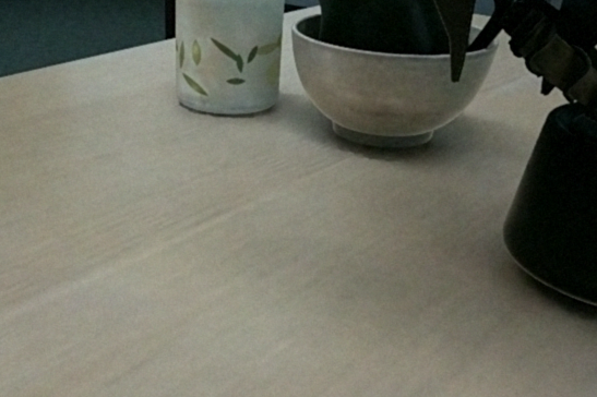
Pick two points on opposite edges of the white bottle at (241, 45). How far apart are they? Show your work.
Real span ≈ 6.6 cm
Edges: (175, 42), (281, 47)
Span in the image = √((281 - 175)² + (47 - 42)²) = 106 px
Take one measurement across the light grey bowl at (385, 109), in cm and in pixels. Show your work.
Real span ≈ 9.8 cm
Edges: (298, 73), (474, 97)
Span in the image = √((474 - 298)² + (97 - 73)²) = 178 px
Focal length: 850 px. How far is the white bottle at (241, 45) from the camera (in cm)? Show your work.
Distance from the camera = focal length · real span / span in the image = 850 · 6.6 / 106 = 52.9 cm
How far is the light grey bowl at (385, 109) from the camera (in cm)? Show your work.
Distance from the camera = focal length · real span / span in the image = 850 · 9.8 / 178 = 46.8 cm
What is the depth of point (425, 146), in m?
0.495
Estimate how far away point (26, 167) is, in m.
0.444
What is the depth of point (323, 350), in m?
0.300
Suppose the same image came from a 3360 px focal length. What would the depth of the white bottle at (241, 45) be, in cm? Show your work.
Distance from the camera = focal length · real span / span in the image = 3360 · 6.6 / 106 = 209.2 cm
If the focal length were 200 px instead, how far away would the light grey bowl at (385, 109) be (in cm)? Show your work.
Distance from the camera = focal length · real span / span in the image = 200 · 9.8 / 178 = 11.0 cm
